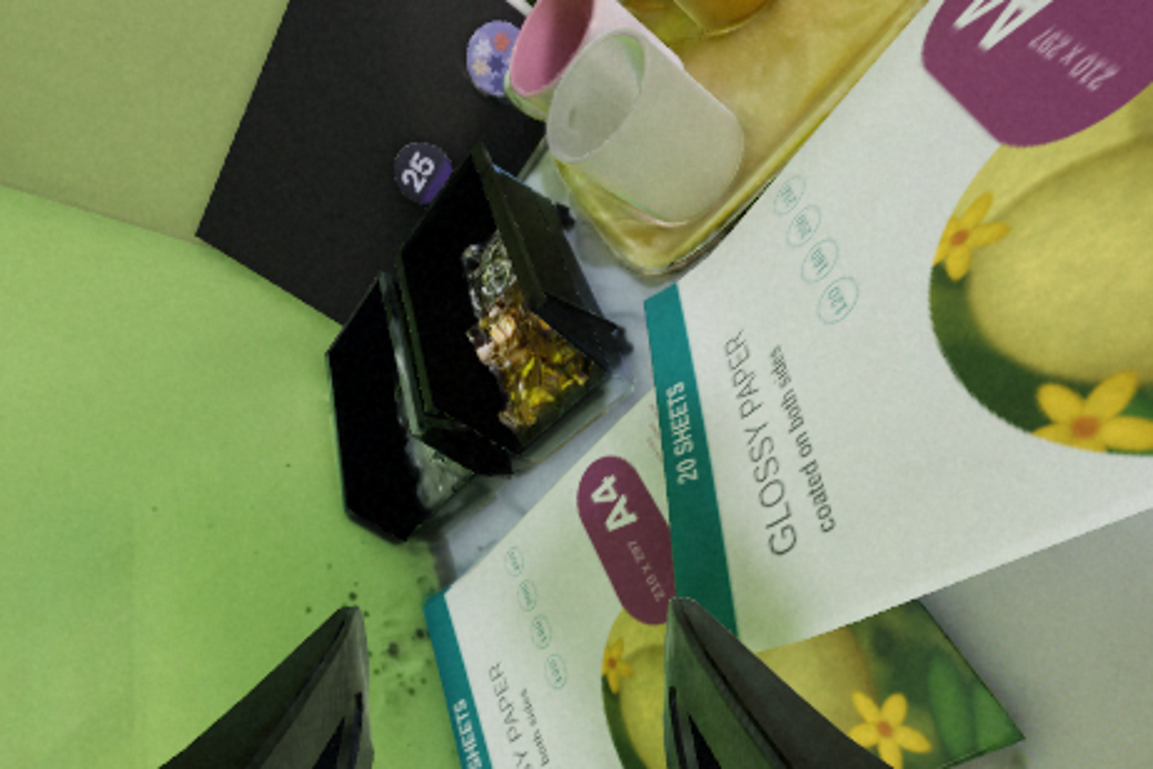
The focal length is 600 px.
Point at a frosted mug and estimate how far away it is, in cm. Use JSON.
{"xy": [662, 143], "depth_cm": 34.0}
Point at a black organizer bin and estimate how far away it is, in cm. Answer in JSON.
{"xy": [465, 205], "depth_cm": 50.2}
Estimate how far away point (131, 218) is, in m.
0.60
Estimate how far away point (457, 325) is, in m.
0.50
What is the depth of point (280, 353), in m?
0.60
